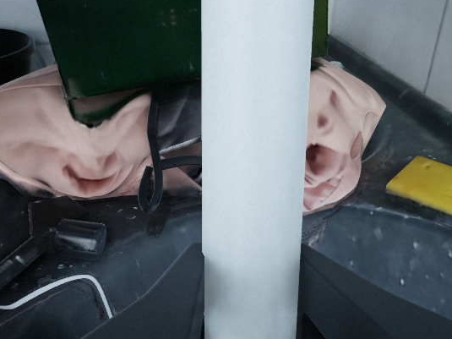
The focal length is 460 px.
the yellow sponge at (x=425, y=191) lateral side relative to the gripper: right
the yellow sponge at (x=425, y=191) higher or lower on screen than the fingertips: higher
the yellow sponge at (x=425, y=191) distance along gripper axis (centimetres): 30
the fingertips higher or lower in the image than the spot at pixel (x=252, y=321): higher
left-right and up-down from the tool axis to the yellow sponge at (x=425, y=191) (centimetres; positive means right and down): 19, 14
